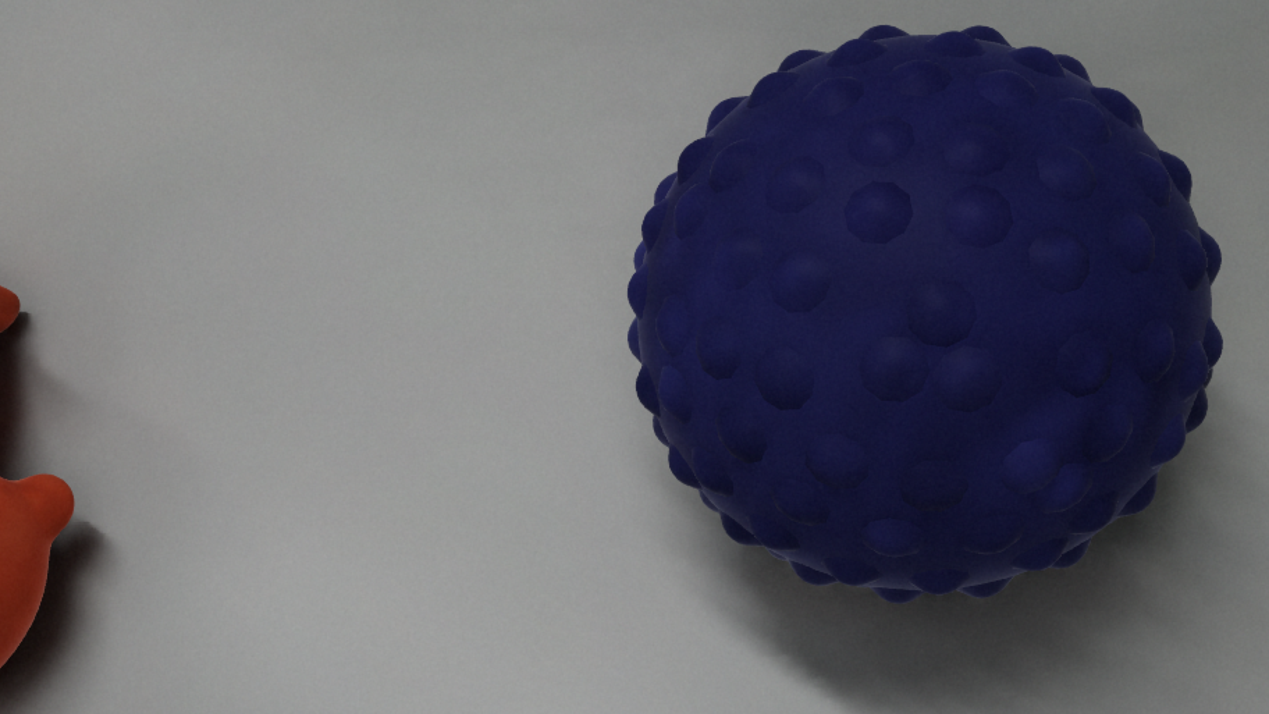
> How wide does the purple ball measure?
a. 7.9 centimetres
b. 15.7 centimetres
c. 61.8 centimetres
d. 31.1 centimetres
a
